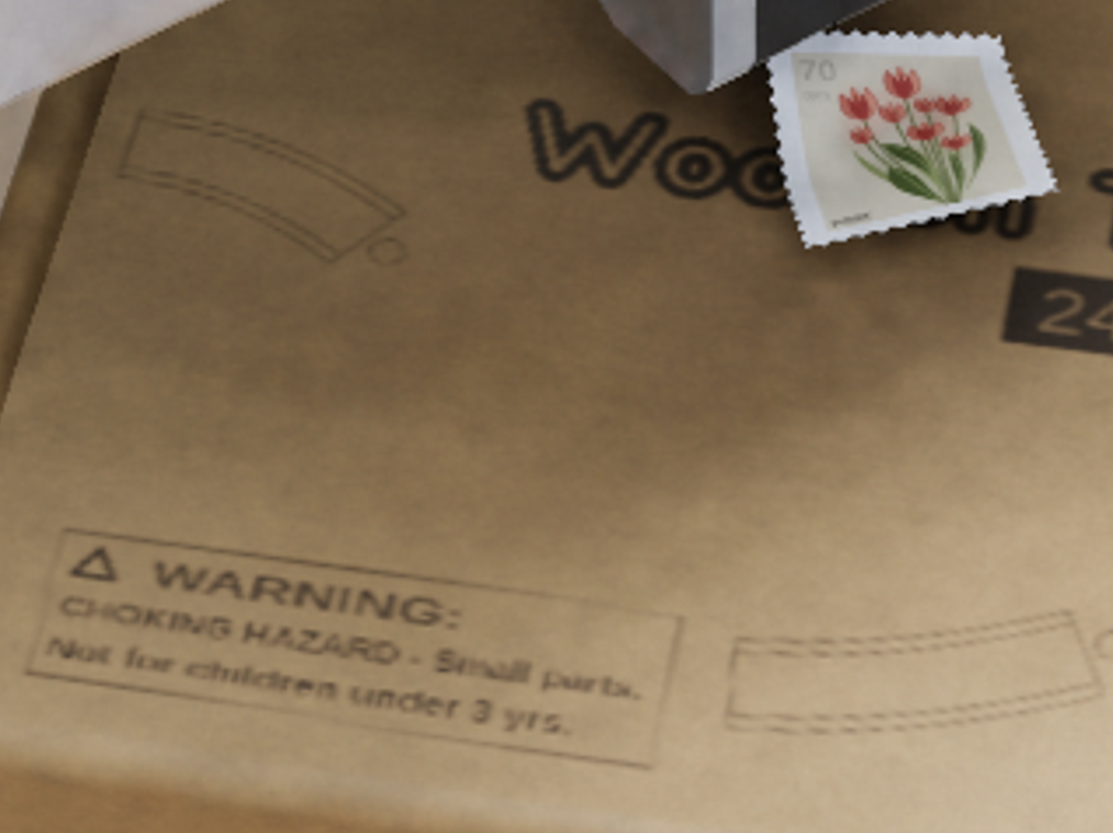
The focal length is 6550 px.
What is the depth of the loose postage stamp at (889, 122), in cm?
60.3
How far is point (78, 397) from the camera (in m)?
0.554
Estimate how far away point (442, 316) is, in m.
0.560
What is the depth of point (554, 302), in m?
0.561
